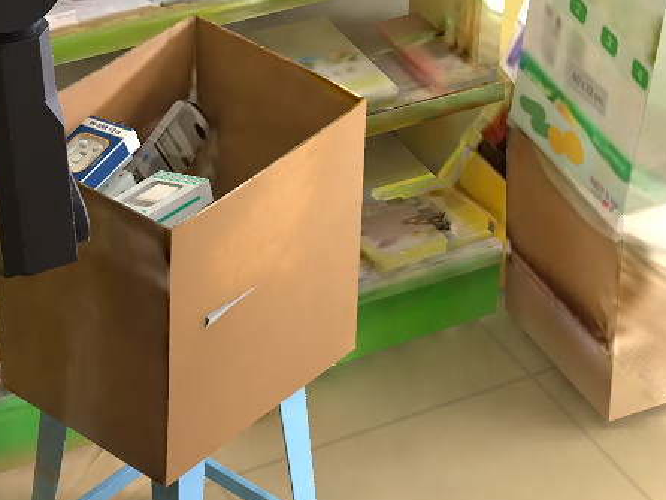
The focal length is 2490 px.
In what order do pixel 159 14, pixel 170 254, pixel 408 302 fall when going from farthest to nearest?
pixel 408 302, pixel 159 14, pixel 170 254

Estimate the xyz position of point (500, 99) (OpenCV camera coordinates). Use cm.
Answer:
(28.1, -25.2, 416.8)

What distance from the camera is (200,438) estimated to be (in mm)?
3329

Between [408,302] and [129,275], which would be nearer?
[129,275]

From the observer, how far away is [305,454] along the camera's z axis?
363.2 cm

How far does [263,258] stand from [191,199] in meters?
0.125

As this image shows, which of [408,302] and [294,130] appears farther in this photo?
[408,302]

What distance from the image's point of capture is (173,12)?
374.8 centimetres

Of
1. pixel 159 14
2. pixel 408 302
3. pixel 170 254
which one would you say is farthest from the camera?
pixel 408 302

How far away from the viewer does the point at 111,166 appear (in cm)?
331.0

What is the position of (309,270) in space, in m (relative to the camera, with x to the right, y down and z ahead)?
(-0.031, 0.028, 3.363)

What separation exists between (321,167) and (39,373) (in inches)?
19.17

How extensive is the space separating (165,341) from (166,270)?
11.0cm

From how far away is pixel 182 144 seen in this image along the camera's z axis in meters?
3.505

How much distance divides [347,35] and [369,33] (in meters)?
0.039

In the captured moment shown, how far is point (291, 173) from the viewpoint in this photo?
3.231m

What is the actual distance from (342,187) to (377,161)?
1.148 meters

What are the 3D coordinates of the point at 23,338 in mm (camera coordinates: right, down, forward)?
(-421, 120, 3379)

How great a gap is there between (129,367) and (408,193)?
126.2cm

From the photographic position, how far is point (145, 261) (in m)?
3.127

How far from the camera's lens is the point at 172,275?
311.3cm

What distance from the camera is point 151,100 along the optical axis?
347.9 cm

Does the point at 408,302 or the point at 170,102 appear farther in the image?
the point at 408,302
